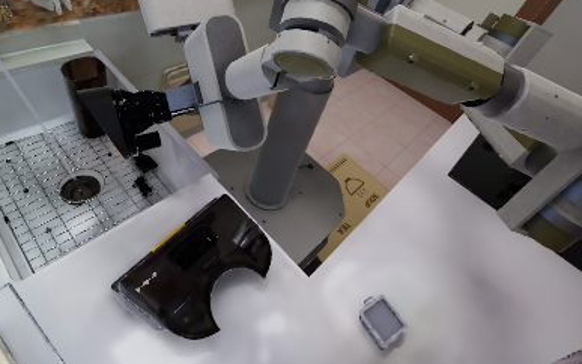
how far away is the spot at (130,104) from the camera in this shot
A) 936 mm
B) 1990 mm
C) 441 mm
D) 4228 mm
C) 441 mm
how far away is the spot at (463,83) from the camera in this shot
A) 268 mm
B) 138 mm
A) 268 mm
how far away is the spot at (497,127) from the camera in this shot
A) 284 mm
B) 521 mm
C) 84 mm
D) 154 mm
B) 521 mm
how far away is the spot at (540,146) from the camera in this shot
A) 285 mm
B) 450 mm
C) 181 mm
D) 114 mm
B) 450 mm
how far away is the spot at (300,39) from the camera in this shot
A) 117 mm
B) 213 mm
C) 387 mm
B) 213 mm
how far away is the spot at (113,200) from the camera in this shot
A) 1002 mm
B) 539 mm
A) 1002 mm
